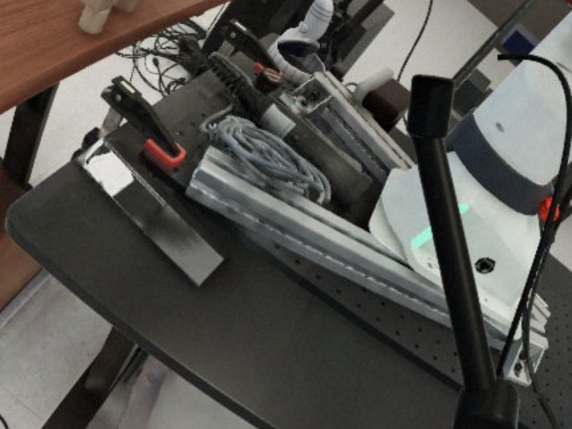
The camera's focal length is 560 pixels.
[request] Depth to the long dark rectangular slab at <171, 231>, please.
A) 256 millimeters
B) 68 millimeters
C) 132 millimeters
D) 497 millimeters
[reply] D
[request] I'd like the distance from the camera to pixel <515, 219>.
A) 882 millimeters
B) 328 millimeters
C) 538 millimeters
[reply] C
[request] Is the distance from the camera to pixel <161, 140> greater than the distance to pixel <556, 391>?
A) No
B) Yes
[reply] A
